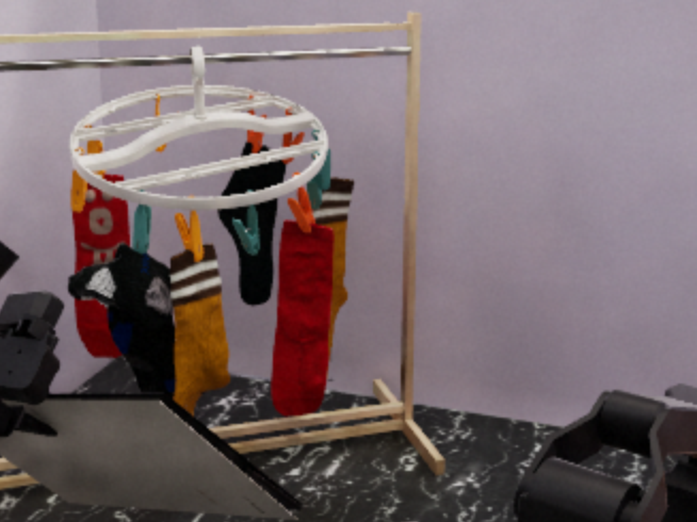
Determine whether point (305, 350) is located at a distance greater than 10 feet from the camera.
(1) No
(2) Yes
(1)
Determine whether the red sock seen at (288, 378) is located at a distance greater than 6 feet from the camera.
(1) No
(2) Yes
(1)
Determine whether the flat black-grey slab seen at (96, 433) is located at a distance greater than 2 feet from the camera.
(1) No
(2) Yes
(2)
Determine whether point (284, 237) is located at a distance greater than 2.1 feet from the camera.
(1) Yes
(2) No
(1)
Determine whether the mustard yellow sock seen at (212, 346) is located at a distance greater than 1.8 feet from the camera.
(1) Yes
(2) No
(1)
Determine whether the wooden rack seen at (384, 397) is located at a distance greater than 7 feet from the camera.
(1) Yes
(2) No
(2)
